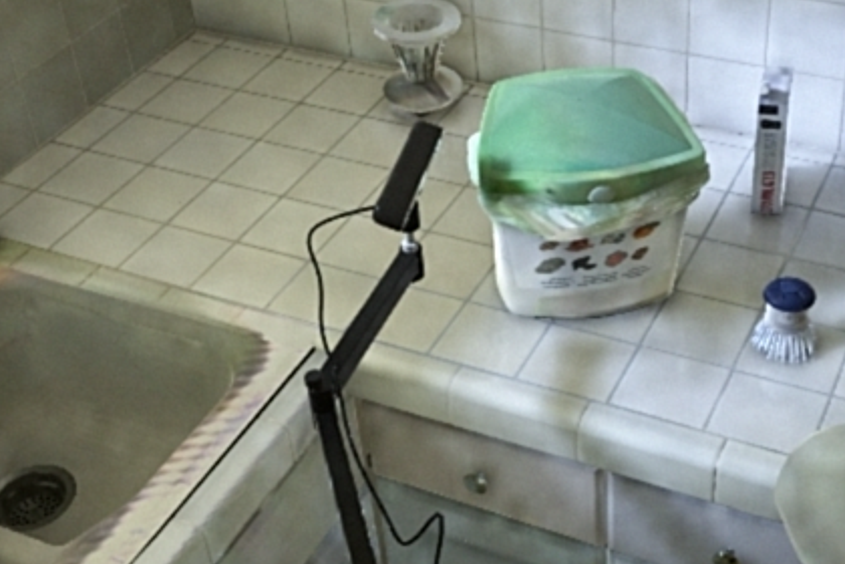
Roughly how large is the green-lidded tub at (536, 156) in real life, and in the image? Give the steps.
Real span ≈ 29.5 cm
Edges: (569, 68), (618, 313)
Span in pixels = sqrt((618 - 569)^2 + (313 - 68)^2) = 250 px
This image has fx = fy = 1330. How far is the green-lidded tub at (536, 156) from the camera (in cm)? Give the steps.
Depth = focal length * real span / span in pixels = 1330 * 29.5 / 250 = 156.9 cm
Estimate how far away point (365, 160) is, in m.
1.885
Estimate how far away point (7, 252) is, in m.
1.743
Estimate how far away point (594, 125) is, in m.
1.480
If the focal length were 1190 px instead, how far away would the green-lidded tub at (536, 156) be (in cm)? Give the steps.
Depth = focal length * real span / span in pixels = 1190 * 29.5 / 250 = 140.4 cm
